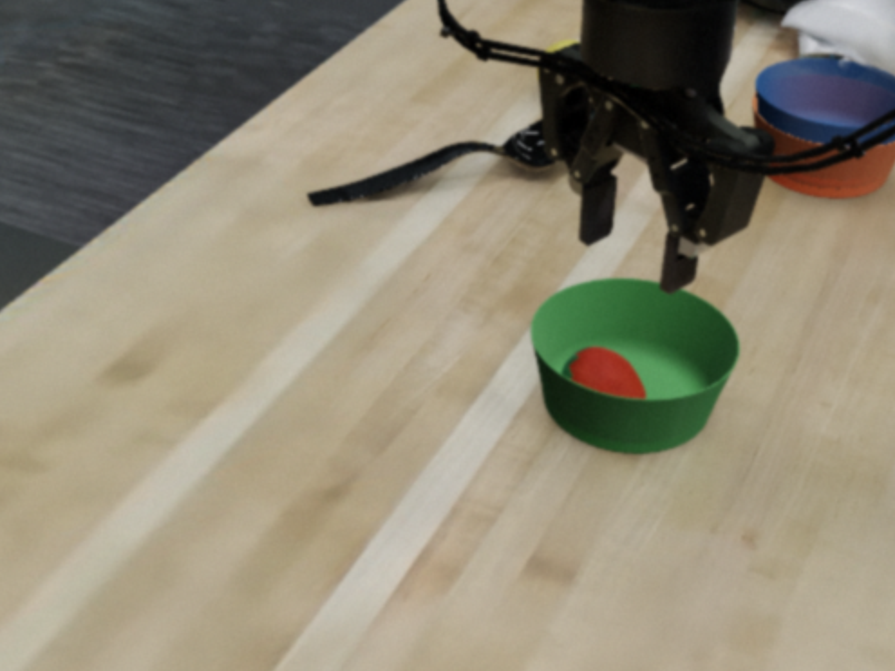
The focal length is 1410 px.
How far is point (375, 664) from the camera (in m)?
0.671
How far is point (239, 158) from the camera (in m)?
1.064
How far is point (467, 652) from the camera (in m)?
0.679
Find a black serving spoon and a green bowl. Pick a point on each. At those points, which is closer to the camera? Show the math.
Black serving spoon: pixel (521, 147), depth ≈ 107.7 cm
Green bowl: pixel (697, 333), depth ≈ 84.7 cm
Depths: 84.7 < 107.7
Answer: green bowl
